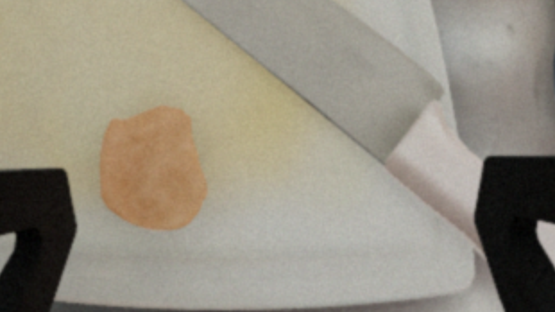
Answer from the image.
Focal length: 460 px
[request] Width across the flat tan chicken located at (x=158, y=165), please.
1. 1.5 in
2. 2.2 in
[reply] 1
[request] Tell me how far into the scene the white handled kitchen knife located at (x=425, y=160) sits, measured from the camera.
1. 11.9 in
2. 7.0 in
3. 4.1 in
[reply] 2
